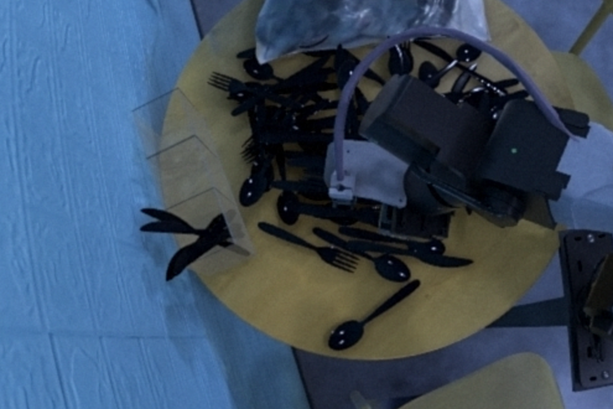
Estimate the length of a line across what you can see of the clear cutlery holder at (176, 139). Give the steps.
Real size: about 24.2 cm
Opposite edges: (157, 96), (223, 270)
Apparent size = sqrt((223 - 157)^2 + (270 - 96)^2) = 186 px
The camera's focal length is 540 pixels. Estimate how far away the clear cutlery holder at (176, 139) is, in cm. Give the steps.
Depth = focal length * real size / apparent size = 540 * 24.2 / 186 = 70.3 cm
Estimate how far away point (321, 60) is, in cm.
73.4
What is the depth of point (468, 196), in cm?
36.1
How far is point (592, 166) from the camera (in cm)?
30.4
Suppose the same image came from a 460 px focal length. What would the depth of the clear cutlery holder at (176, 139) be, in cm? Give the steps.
Depth = focal length * real size / apparent size = 460 * 24.2 / 186 = 59.8 cm
